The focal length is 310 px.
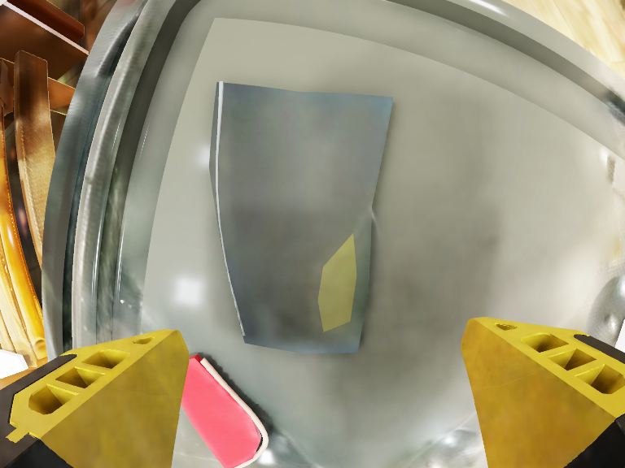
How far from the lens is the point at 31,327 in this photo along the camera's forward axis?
0.981 feet

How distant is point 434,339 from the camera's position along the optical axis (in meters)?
0.157

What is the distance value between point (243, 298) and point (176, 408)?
0.075m

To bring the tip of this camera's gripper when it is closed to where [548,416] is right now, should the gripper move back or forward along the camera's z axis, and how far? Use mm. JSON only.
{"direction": "back", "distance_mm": 47}

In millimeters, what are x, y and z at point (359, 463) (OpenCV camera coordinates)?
(31, 154, 166)

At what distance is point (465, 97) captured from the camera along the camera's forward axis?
0.146 metres

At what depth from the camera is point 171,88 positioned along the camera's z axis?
0.161 meters

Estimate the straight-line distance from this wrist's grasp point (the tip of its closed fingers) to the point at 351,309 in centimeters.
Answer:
6.1

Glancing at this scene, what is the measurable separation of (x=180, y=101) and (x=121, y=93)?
0.037 meters

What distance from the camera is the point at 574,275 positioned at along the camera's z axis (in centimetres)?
15.2

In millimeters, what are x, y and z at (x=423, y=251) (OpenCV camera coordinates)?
(58, 9, 154)

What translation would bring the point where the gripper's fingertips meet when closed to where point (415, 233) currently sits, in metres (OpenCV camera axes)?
(0.049, -0.035, 0.061)

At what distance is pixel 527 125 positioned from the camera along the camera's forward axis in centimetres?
14.6

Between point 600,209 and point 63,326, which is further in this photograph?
point 63,326

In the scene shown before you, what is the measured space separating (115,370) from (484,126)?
0.632ft

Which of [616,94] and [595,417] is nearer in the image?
[595,417]

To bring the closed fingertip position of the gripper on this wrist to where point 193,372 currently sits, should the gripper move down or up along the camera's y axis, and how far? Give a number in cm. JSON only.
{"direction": "down", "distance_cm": 4.5}

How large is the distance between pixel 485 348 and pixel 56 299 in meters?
0.273

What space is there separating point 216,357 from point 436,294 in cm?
12.8

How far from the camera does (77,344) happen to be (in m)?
0.157

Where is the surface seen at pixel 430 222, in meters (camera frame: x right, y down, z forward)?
(0.061, -0.006, 0.153)

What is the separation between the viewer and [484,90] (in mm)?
145

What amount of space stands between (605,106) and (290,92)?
9.48 inches

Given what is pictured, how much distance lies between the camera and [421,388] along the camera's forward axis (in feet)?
0.526
